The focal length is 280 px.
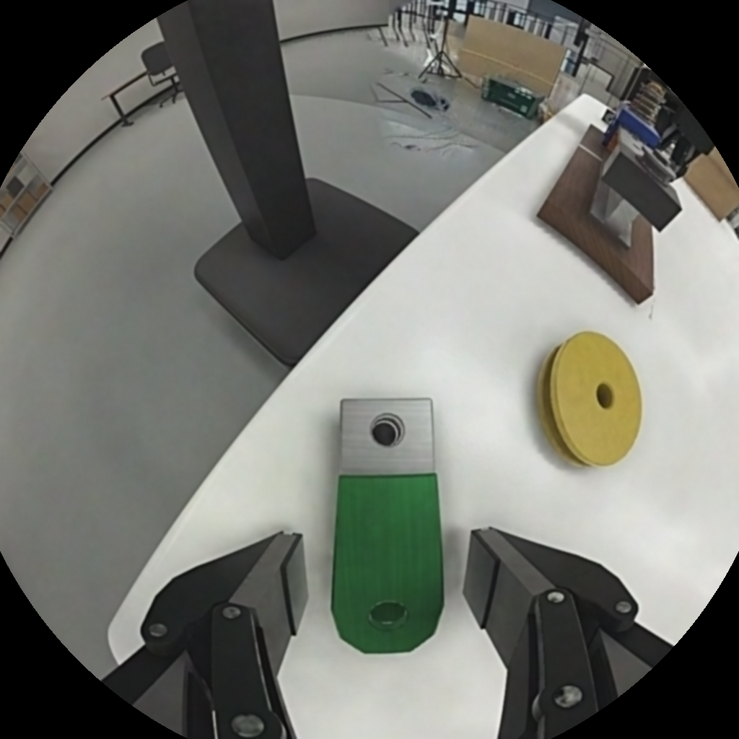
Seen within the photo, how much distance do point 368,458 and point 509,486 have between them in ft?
0.19

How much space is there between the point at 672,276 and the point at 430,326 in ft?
0.77

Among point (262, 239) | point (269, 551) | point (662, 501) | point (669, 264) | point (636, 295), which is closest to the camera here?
point (269, 551)

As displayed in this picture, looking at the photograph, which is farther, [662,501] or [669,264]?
[669,264]

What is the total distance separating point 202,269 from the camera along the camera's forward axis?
76.4 cm

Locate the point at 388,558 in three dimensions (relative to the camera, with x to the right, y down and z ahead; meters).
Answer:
(0.005, 0.050, 0.063)

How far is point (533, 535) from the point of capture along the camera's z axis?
0.08 m

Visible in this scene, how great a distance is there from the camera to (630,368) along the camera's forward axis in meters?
0.09

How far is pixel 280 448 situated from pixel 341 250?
77.4cm

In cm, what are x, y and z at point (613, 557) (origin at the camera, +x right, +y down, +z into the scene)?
(11.5, 8.9, 7.7)

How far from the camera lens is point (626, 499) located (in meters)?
0.09

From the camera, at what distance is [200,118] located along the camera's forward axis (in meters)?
0.35

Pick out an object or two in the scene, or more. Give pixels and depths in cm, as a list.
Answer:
- sheave (599,411): 8.4 cm
- green bracket (390,539): 6.5 cm

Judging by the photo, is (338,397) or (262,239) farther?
(262,239)

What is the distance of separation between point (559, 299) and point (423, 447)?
103mm

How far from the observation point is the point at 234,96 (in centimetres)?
28.8

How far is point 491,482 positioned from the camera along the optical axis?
0.09 metres

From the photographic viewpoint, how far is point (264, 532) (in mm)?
86
